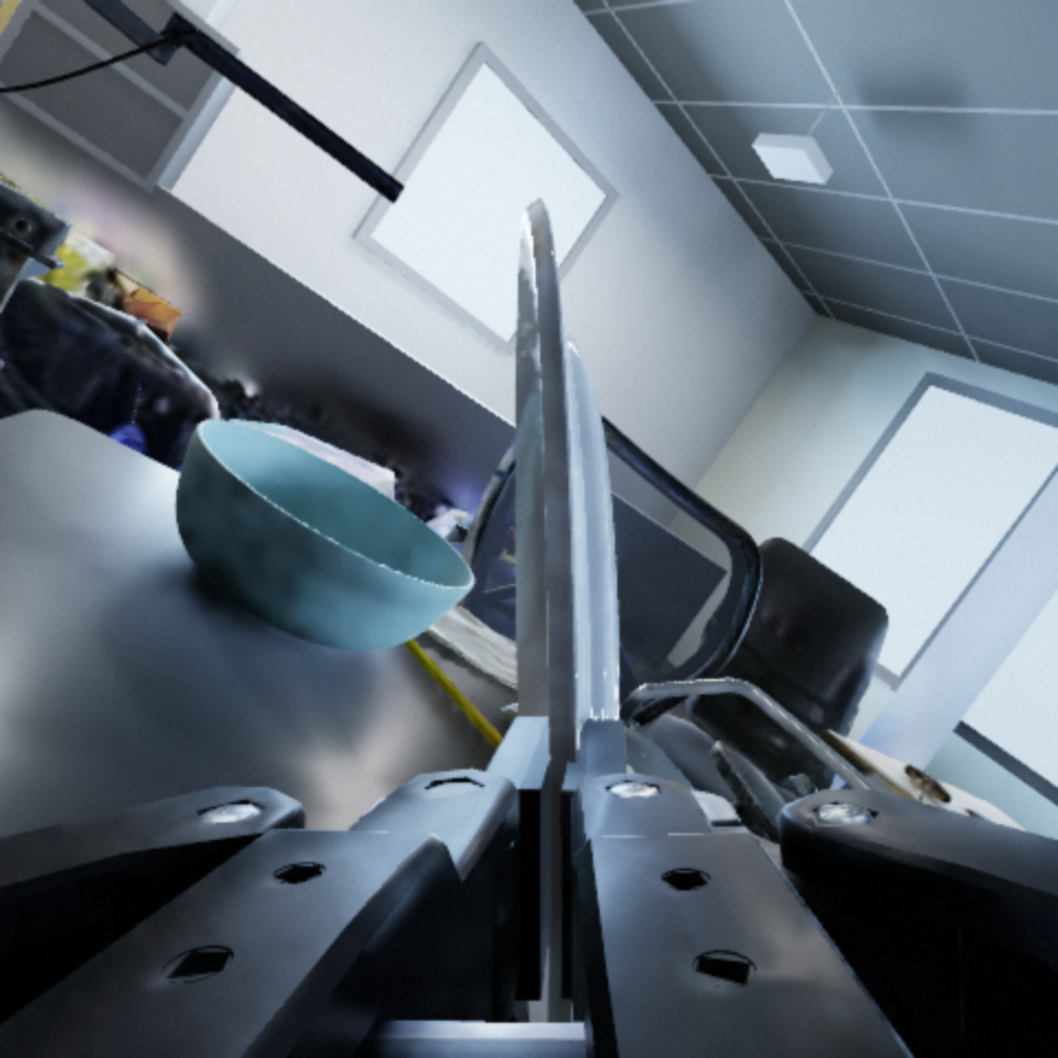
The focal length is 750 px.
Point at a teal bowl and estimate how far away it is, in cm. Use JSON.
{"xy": [270, 512], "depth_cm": 34.7}
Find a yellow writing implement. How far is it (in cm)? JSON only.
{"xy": [426, 664], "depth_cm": 46.8}
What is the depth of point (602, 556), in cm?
12.0
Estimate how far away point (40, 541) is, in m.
0.333
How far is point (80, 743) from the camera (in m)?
0.241
